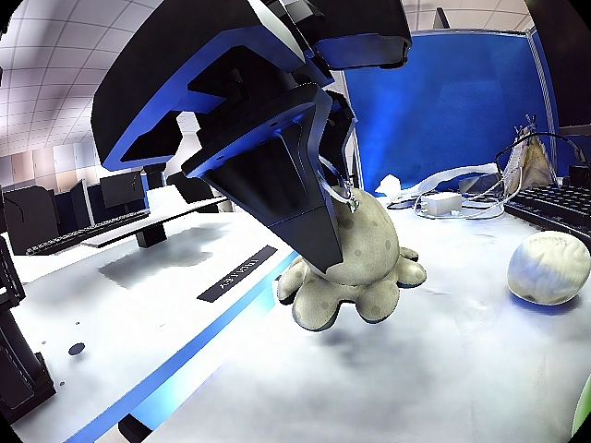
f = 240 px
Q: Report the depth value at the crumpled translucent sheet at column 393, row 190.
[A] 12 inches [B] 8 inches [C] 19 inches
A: [C] 19 inches
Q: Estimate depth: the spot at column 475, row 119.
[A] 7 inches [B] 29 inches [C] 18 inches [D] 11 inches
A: [C] 18 inches
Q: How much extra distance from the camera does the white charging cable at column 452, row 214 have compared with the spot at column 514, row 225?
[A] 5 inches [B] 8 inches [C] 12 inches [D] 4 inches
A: [D] 4 inches
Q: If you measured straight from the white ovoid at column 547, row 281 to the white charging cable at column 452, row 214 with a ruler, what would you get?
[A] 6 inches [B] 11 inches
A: [B] 11 inches
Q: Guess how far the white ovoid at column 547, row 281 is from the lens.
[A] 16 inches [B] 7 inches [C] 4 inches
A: [C] 4 inches
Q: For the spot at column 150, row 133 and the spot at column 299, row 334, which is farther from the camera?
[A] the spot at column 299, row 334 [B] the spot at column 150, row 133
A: [A] the spot at column 299, row 334
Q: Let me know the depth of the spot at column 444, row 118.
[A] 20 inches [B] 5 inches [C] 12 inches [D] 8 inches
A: [A] 20 inches
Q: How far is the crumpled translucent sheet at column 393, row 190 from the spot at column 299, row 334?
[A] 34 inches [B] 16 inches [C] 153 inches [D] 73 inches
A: [B] 16 inches
